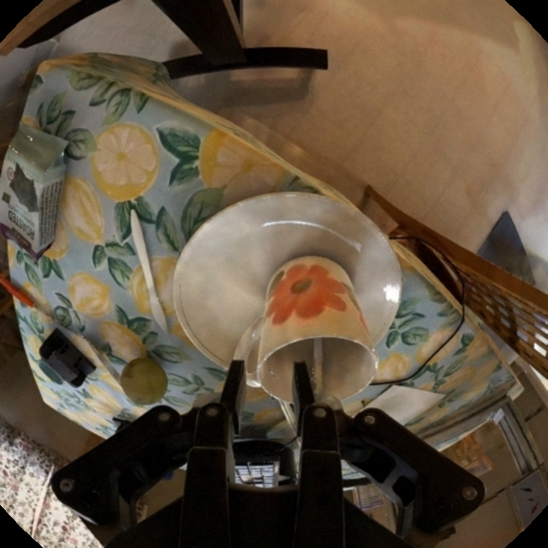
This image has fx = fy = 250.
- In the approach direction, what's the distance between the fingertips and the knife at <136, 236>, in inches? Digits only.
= 4.1
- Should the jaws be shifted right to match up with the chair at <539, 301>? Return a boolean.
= true
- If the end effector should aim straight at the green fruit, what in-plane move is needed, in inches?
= 6.0 left; 4.4 down
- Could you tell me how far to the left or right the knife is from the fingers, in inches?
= 5.2 left
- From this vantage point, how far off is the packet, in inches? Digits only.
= 6.3
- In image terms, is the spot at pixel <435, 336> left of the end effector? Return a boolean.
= false
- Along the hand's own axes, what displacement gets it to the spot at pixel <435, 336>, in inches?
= 9.1 right; 2.8 down; 5.9 forward
